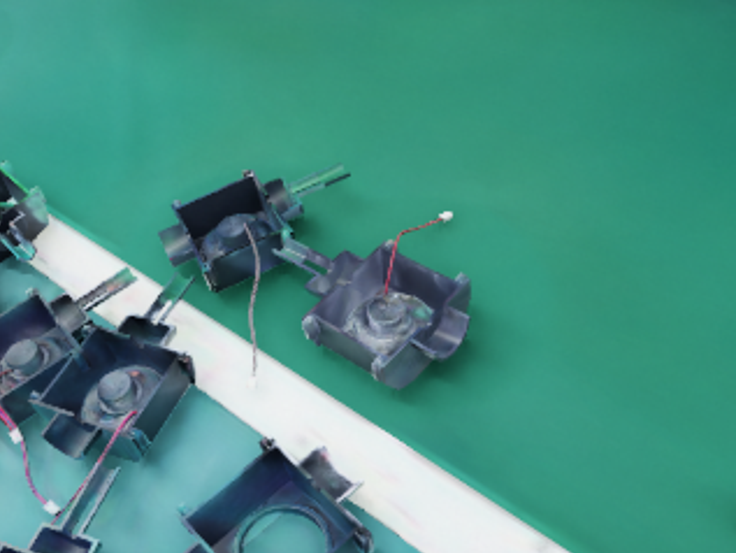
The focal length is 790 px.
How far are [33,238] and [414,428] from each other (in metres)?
0.303

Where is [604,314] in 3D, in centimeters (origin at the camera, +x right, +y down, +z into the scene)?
(11.9, 2.1, 41.8)

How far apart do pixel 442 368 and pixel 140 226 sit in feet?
0.770

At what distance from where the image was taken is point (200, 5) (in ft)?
2.361

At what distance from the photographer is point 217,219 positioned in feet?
1.619

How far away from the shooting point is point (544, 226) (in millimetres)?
468

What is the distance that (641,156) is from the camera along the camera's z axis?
498 mm

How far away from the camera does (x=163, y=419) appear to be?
0.395 metres

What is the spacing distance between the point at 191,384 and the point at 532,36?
1.194 feet

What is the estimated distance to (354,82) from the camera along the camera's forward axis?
0.598 m

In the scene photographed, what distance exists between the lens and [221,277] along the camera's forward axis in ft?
1.484

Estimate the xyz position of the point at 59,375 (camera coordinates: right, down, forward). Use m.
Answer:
(-0.162, 0.052, 0.395)

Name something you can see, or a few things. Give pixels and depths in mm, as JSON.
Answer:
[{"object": "black speaker housing", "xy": [384, 307], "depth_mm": 408}, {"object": "dark housing", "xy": [96, 400], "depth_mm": 403}]

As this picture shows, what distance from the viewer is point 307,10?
683mm
